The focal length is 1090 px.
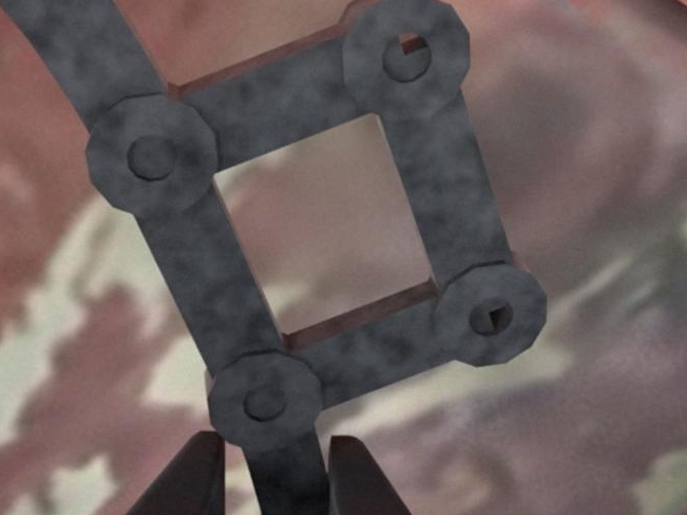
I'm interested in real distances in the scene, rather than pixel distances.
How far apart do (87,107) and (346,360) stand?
1.30 inches

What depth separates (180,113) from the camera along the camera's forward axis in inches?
3.40

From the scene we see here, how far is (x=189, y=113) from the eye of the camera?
86 millimetres

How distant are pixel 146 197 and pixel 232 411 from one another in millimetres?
23

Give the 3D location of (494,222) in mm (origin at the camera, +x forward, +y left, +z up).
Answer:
(96, -13, 3)

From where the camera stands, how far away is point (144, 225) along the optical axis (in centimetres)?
9.1

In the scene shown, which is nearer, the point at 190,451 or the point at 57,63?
the point at 57,63

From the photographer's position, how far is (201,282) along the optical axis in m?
0.094

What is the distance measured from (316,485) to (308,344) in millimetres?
16

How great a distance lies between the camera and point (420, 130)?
3.60 inches

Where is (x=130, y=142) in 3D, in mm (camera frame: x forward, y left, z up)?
(87, 17, 9)

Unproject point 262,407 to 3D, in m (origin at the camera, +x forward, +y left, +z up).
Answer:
(0.101, 0.007, -0.014)

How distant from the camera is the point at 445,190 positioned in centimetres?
9.4

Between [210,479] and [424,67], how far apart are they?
4.1 cm

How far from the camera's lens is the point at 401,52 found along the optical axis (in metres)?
0.088

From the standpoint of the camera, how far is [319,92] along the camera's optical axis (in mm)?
88

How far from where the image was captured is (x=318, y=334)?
10.0cm
